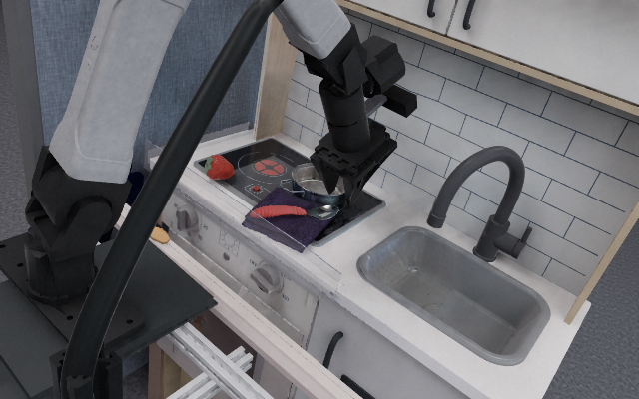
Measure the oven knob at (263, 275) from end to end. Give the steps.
True size ≈ 4.1 cm
Edge pixels: (257, 268), (276, 289)
Size in the image = √((276 - 257)² + (289 - 268)²) = 28 px
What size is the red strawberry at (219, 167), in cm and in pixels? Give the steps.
True size ≈ 4.4 cm
Edge pixels: (204, 167), (233, 167)
Size in the image = 233 - 204 = 29 px
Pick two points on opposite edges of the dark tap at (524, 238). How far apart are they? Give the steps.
True size ≈ 5.0 cm
Edge pixels: (514, 258), (530, 227)
Size in the image = √((530 - 514)² + (258 - 227)²) = 35 px
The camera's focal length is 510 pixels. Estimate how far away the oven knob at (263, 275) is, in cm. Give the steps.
Distance = focal length · true size / size in the image = 510 · 4.1 / 28 = 74.7 cm
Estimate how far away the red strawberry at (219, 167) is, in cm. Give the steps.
Distance = focal length · true size / size in the image = 510 · 4.4 / 29 = 77.4 cm
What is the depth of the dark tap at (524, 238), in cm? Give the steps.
Distance = focal length · true size / size in the image = 510 · 5.0 / 35 = 72.9 cm
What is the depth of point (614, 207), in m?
0.677
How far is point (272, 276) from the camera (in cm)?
72.6
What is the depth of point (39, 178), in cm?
48.6
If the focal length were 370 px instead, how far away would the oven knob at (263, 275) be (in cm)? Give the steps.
Distance = focal length · true size / size in the image = 370 · 4.1 / 28 = 54.2 cm
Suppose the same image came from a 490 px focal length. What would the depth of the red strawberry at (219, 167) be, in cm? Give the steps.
Distance = focal length · true size / size in the image = 490 · 4.4 / 29 = 74.3 cm
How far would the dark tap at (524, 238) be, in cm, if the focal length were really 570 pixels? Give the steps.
Distance = focal length · true size / size in the image = 570 · 5.0 / 35 = 81.4 cm
